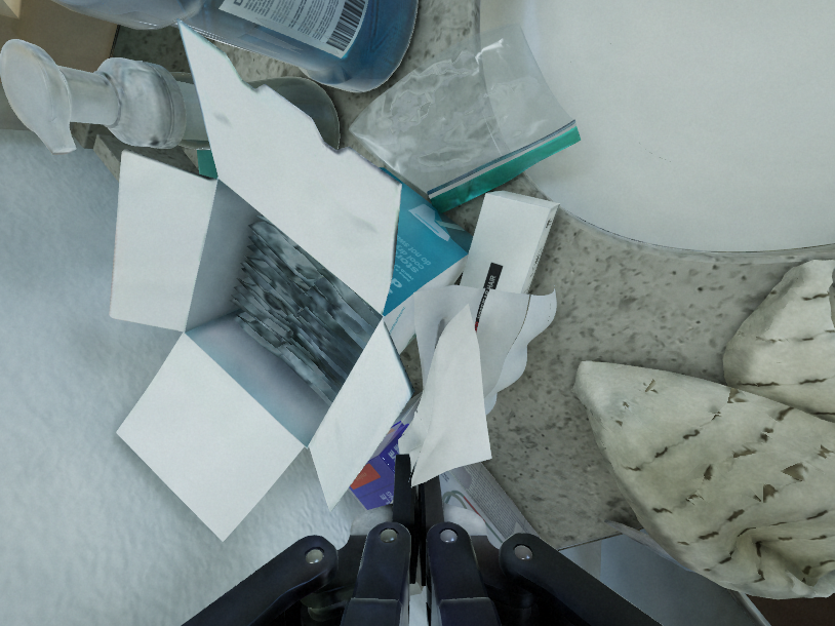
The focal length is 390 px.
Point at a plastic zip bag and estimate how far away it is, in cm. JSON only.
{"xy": [485, 131], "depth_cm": 26.4}
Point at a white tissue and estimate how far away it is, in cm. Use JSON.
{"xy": [458, 359], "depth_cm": 11.8}
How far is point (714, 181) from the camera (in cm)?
30.0
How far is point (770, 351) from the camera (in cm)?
22.4
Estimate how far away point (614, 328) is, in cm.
27.3
